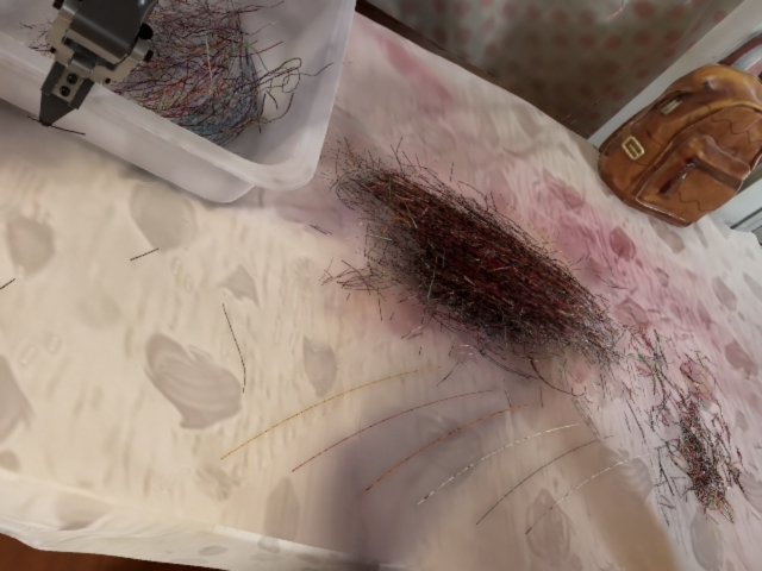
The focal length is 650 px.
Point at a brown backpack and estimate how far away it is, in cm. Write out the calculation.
Pixel: (692, 143)
Edges: (666, 88), (742, 181)
Apparent size = sqrt((742 - 666)^2 + (181 - 88)^2) = 120 px
Real size: about 16.7 cm
Depth = focal length * real size / apparent size = 650 * 16.7 / 120 = 90.5 cm
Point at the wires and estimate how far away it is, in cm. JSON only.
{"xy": [229, 95], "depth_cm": 56.5}
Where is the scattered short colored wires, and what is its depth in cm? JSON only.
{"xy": [684, 400], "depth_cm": 75.2}
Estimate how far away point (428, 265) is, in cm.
59.1
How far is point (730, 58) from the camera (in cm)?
87.0
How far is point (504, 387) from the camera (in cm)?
60.1
